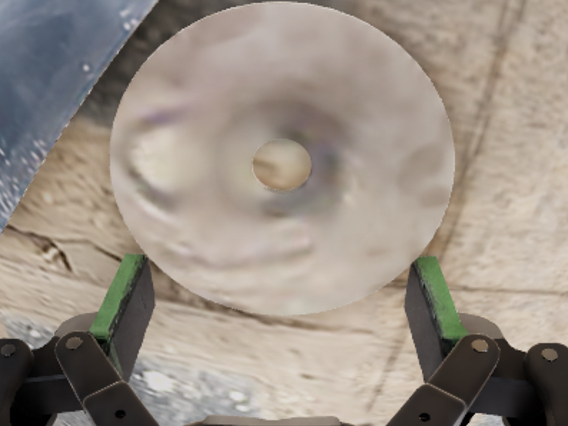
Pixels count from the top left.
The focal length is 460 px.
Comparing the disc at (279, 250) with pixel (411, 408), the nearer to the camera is pixel (411, 408).
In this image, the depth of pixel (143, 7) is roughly 4 inches.
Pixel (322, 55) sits 4 inches from the camera.
